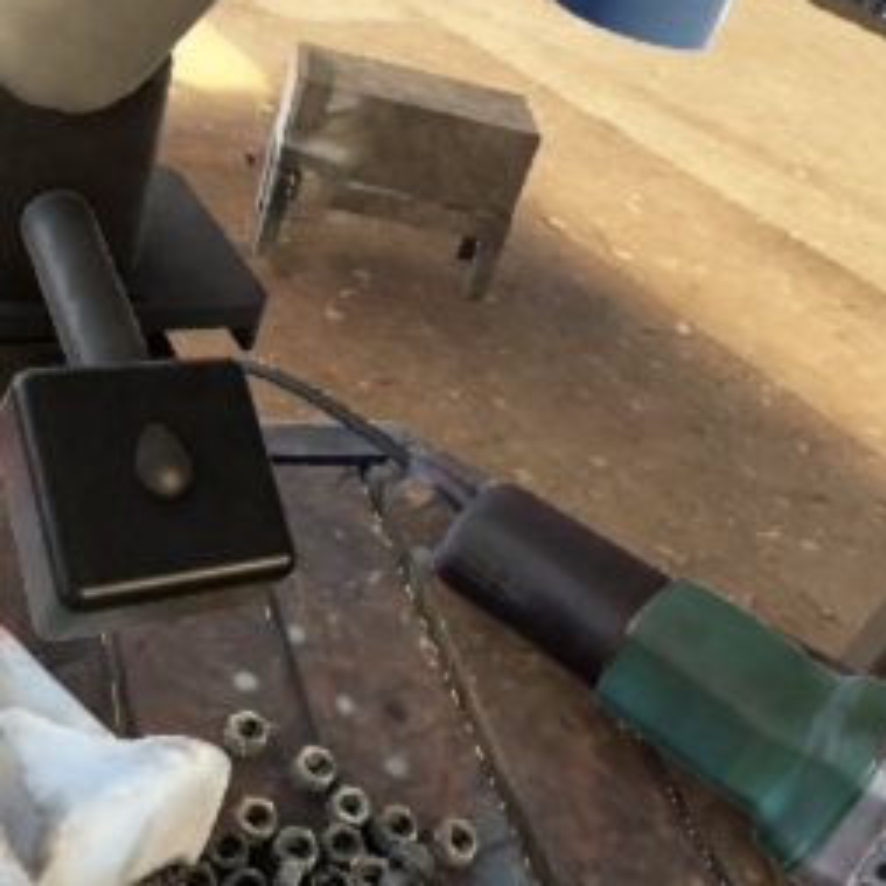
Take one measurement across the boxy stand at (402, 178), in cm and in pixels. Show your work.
Physical size ≈ 42.0 cm
Opposite edges: (270, 147), (514, 205)
Size in pixels = √((514 - 270)² + (205 - 147)²) = 251 px
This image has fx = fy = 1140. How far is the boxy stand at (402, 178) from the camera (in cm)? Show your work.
Depth = focal length · physical size / size in pixels = 1140 · 42.0 / 251 = 190.8 cm
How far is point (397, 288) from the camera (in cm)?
199.3
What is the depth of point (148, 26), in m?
0.197
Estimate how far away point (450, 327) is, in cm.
193.6
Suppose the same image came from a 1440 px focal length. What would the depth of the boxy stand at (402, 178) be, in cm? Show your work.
Depth = focal length · physical size / size in pixels = 1440 · 42.0 / 251 = 241.0 cm
